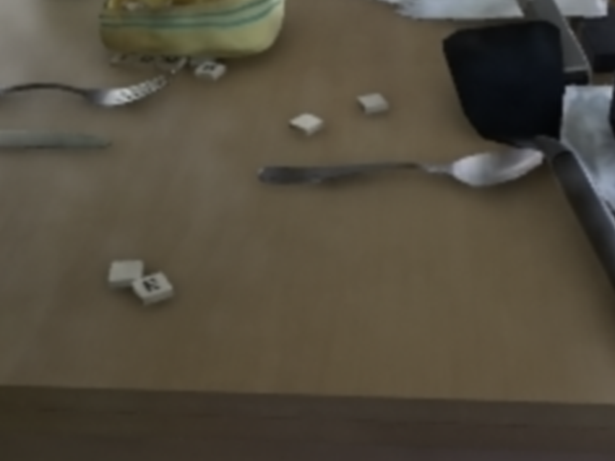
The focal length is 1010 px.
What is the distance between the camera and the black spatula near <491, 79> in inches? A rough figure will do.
I'd estimate 30 in.
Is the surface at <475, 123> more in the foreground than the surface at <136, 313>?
No.
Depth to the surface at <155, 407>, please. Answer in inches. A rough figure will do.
Roughly 21 in from the viewpoint.
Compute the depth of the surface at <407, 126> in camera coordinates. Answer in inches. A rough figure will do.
Estimated at 30 in.
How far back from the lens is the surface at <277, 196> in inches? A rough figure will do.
It's about 27 in away.
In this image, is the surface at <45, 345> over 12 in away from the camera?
Yes.
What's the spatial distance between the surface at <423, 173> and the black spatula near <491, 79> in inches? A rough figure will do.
Around 4 in, point to point.
